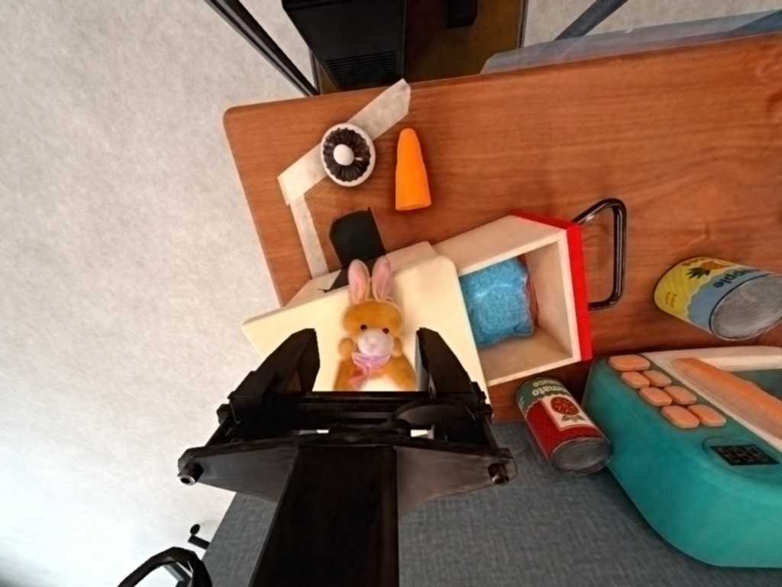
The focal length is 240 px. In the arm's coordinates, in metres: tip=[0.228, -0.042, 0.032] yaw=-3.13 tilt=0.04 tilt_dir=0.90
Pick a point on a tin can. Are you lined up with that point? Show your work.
Tin can: at (713, 282)
Spot straight below the gripper: (368, 338)
Error right in the image ≈ 0.297 m
Error up in the image ≈ 0.001 m
Image right, in the arm's axes = (cos(yaw), sin(yaw)) = (cos(-3.13), sin(-3.13)) = (-1.000, -0.012)
Image up, in the arm's axes = (-sin(yaw), cos(yaw)) = (0.012, -1.000)
Move = error right · image right + error up · image up = 0.297 · (-1.000, -0.012) + 0.001 · (0.012, -1.000) = (-0.297, -0.005) m
New position = tip + move = (0.228, -0.042) + (-0.297, -0.005) = (-0.069, -0.047) m
Length of the move = √((-0.297)² + (-0.005)²) = 0.297 m
Lined up (within 0.02 m)? 0.297 ≥ 0.02, so no
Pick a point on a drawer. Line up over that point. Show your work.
Drawer: at (508, 235)
Spot straight below the gripper: (368, 338)
Error right in the image ≈ 0.101 m
Error up in the image ≈ 0.044 m
Image right, in the arm's axes = (cos(yaw), sin(yaw)) = (cos(-3.13), sin(-3.13)) = (-1.000, -0.012)
Image up, in the arm's axes = (-sin(yaw), cos(yaw)) = (0.012, -1.000)
Move = error right · image right + error up · image up = 0.101 · (-1.000, -0.012) + 0.044 · (0.012, -1.000) = (-0.100, -0.045) m
New position = tip + move = (0.228, -0.042) + (-0.100, -0.045) = (0.128, -0.087) m
Length of the move = √((-0.100)² + (-0.045)²) = 0.110 m
Lined up before the move (within 0.02 m)? 0.110 ≥ 0.02, so no
